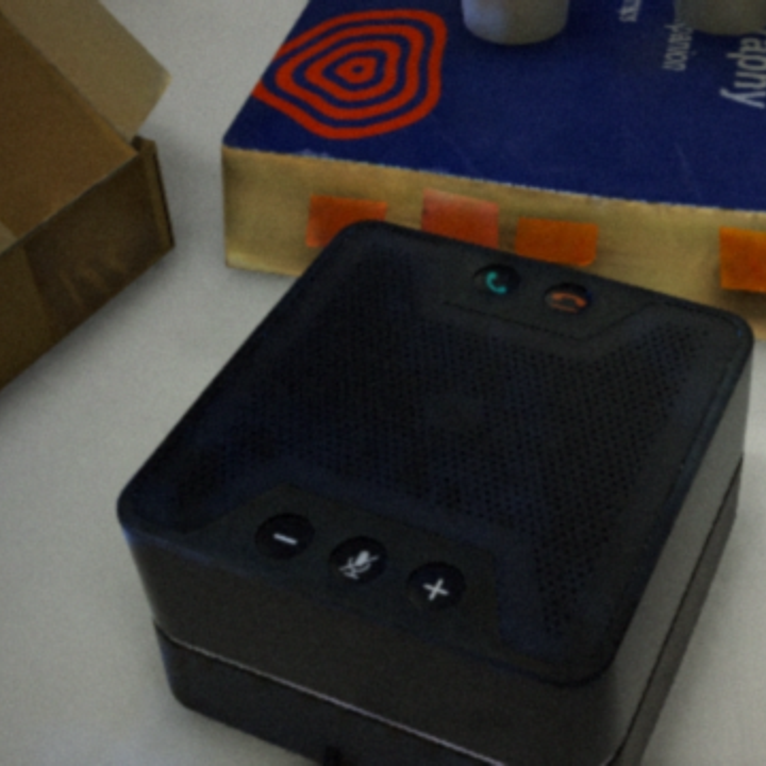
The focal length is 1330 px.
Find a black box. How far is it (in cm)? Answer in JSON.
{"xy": [394, 607], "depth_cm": 27.2}
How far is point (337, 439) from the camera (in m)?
0.30
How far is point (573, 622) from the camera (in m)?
0.27
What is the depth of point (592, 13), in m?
0.49
